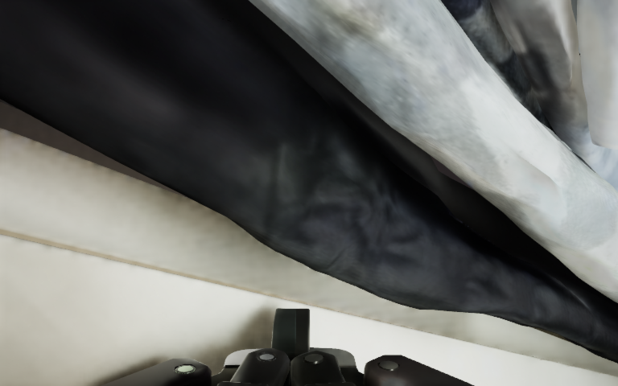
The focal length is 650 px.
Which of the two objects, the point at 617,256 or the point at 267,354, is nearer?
the point at 267,354

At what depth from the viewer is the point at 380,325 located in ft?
0.91

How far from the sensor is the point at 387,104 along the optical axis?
0.549ft

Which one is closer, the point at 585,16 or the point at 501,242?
the point at 585,16

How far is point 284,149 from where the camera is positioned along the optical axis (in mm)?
183

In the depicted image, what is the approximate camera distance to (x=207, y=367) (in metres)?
0.16

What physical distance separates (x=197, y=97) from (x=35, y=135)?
0.28 metres

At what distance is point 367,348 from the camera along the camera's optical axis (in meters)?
0.27

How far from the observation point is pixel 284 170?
18.4cm

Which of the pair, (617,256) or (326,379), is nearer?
(326,379)

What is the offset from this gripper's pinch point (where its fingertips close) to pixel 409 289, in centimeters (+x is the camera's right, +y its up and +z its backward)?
(4.4, 0.8, -4.3)

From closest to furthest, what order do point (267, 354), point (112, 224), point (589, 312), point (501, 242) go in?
point (267, 354) < point (112, 224) < point (589, 312) < point (501, 242)

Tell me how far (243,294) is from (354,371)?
0.170ft

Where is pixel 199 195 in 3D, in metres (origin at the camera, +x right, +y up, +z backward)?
(-0.029, -0.001, -0.171)

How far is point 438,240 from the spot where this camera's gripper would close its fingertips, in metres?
0.08

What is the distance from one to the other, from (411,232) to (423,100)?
0.09 meters

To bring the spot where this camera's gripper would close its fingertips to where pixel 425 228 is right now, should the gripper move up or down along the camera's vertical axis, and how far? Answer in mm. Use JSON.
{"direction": "up", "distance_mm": 31}

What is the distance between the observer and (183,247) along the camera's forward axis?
0.28 m

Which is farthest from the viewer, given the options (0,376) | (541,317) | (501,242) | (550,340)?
(550,340)

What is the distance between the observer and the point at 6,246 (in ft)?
0.46

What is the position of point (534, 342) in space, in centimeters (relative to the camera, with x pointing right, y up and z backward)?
(25.1, -16.6, -72.4)

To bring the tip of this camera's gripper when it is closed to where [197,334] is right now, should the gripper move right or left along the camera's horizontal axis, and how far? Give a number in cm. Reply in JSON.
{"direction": "left", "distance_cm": 2.7}

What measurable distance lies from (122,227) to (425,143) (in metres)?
0.13

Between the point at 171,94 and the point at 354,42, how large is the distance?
4.5 centimetres

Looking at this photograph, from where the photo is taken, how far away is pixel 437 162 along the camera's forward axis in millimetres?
378

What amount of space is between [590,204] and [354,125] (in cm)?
10.3

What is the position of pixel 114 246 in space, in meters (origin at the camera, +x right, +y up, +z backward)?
(-0.075, -0.021, -0.250)
